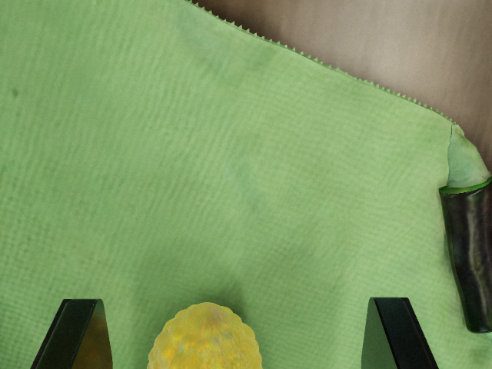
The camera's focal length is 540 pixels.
Prompt: How far to go forward till I'm level with the spot at x=469, y=164? (in inches) Number only.
Response: 1.3

Prompt: Left or right of the gripper: the spot at x=79, y=38?
Response: left

Prompt: In this image, how far are the gripper's fingertips from the spot at x=151, y=1? (in inches) Number only.
Response: 2.9

Prompt: left or right for the spot at x=469, y=164
Response: right

Prompt: Is moving up or moving down in the wrist cam view what aims the gripper at the spot at x=469, y=164?
Response: up

